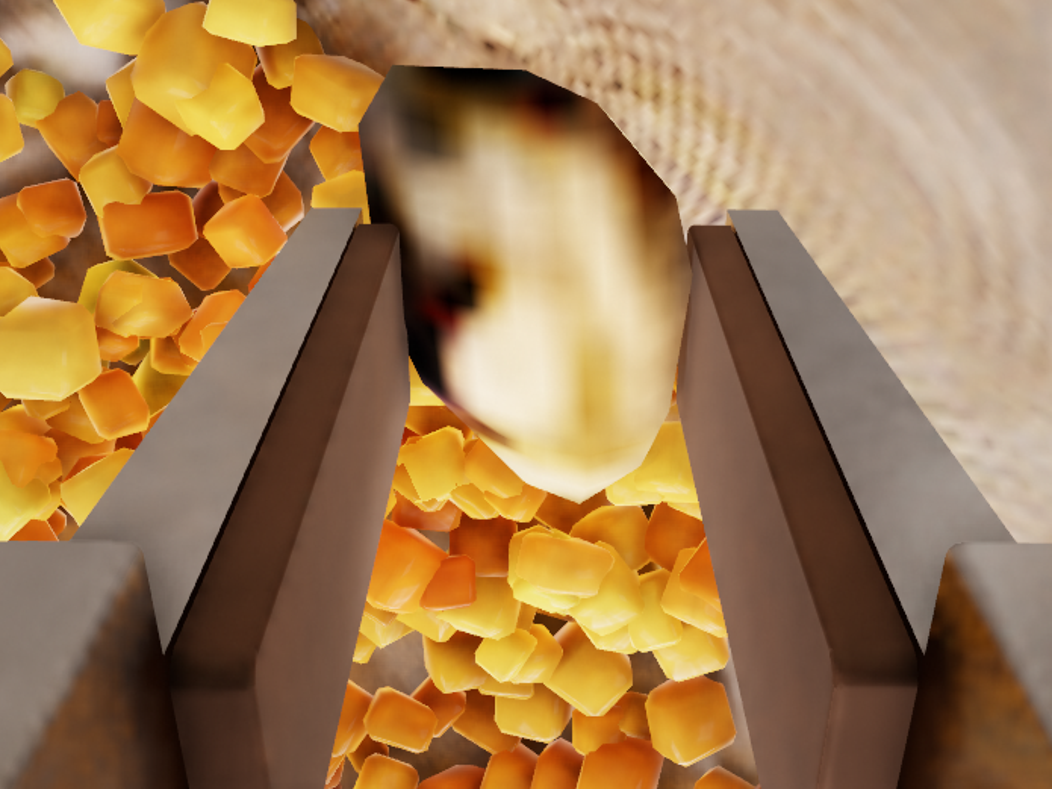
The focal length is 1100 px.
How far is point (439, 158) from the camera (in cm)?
7.5
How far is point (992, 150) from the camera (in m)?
0.09
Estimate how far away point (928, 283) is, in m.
0.11
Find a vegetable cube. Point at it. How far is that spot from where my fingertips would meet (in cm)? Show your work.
Where the fingertips would meet: pixel (543, 313), depth ≈ 8.4 cm
Vegetable cube: pixel (49, 359), depth ≈ 12.8 cm
Ahead = object depth - fingertip depth = 12.8 - 8.4 = 4.4 cm
Right of the fingertips ≈ -5.8 cm
Down from the fingertips ≈ 0.4 cm
Straight-line distance = √(ahead² + right² + down²) = √(4.4² + (-5.8)² + 0.4²) = 7.3 cm
